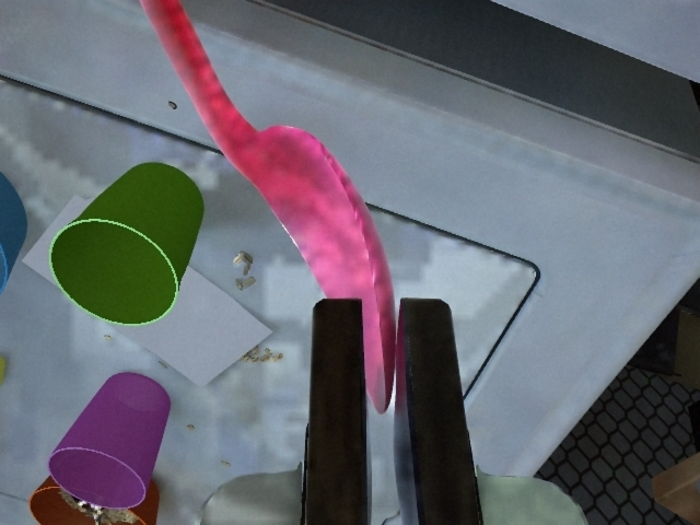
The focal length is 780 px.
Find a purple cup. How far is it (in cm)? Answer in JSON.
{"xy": [105, 441], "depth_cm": 57.0}
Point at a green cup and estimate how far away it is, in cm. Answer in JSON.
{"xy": [107, 243], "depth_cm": 50.3}
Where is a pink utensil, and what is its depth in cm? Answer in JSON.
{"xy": [294, 155], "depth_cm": 14.0}
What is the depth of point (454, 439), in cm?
9.1
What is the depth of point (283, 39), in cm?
44.5
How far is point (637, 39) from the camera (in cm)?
39.3
